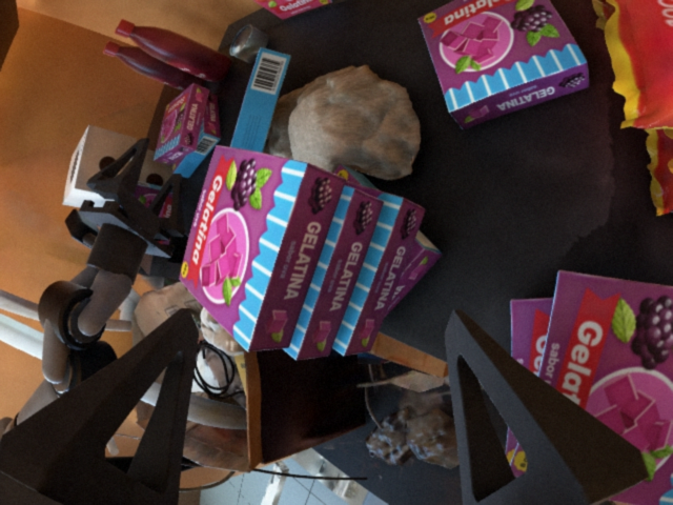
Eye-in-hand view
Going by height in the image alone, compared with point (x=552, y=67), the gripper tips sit lower.
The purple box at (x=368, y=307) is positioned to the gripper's right.
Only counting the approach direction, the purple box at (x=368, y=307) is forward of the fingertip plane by 0.047 meters.
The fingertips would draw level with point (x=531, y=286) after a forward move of 0.045 meters.
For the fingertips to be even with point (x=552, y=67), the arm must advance 0.098 meters.
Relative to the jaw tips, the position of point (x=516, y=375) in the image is lower.
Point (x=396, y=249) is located 0.078 meters from the end effector's fingertips.
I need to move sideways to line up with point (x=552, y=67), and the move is 0.122 meters right.
